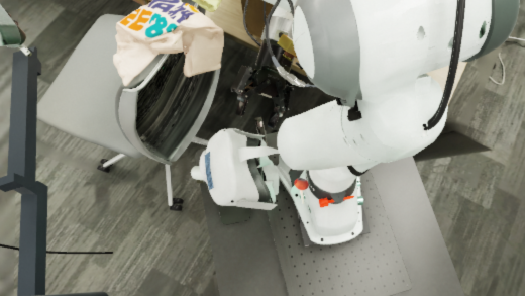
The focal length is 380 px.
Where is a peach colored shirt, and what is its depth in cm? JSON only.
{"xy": [137, 32], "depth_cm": 79.9}
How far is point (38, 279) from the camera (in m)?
0.529
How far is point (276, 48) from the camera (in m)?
0.768
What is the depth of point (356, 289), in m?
0.947
